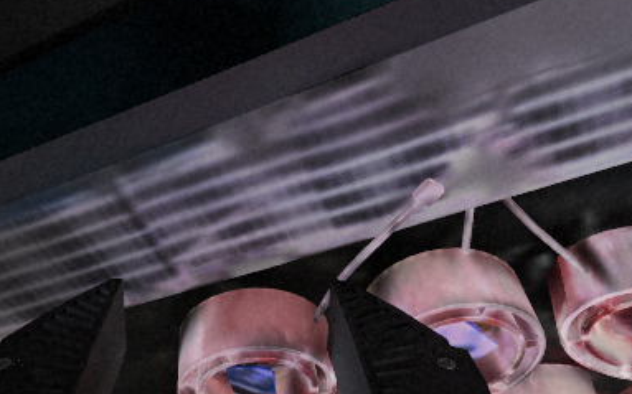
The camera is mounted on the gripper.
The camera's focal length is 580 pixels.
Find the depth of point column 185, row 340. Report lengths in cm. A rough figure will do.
20 cm

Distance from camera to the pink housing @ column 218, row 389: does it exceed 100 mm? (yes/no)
yes

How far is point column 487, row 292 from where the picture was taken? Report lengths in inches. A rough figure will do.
8 in

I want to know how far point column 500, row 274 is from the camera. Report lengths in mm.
201 mm

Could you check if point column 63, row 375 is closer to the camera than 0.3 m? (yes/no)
yes

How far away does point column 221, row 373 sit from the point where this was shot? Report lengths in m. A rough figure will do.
0.22 m

